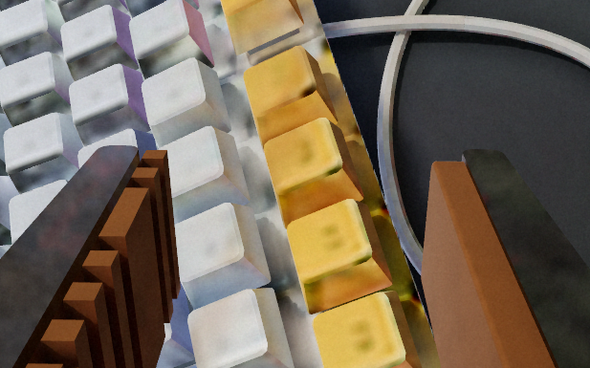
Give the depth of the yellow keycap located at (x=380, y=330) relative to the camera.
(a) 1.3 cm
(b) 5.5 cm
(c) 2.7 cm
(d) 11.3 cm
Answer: (d)
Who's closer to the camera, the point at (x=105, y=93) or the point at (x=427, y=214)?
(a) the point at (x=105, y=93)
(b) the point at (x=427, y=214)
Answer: (b)
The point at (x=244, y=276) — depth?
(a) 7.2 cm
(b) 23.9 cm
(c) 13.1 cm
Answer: (c)
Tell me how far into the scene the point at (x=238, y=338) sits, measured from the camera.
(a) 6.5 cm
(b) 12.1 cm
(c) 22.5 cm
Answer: (b)
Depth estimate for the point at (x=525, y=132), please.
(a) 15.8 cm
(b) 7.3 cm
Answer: (a)
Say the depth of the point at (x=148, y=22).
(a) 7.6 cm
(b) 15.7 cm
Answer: (b)
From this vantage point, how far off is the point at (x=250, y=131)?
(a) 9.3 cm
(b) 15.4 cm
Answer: (b)
